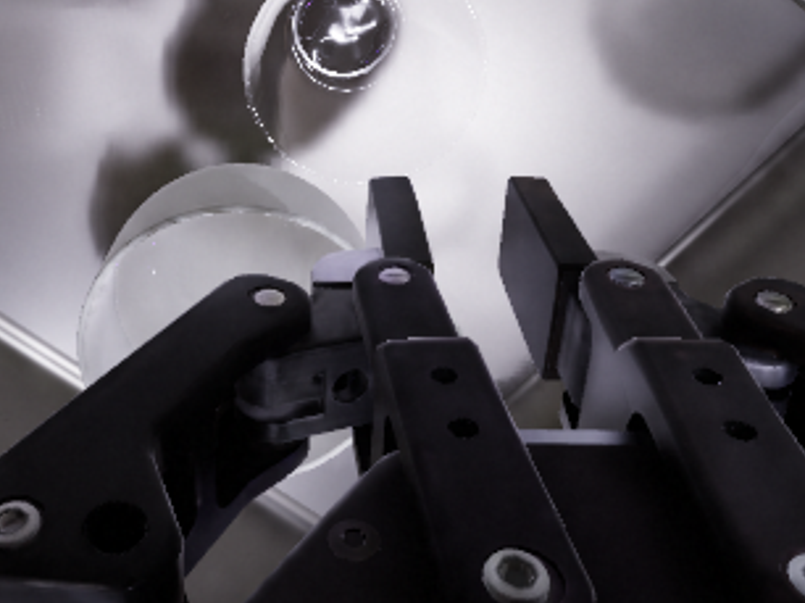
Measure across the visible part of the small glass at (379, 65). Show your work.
Physical size ≈ 7.5 cm
Opposite edges: (245, 65), (486, 65)
Apparent size = 486 - 245 = 241 px
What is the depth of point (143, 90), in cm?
34.6
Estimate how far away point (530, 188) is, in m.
0.16
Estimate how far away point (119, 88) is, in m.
0.34
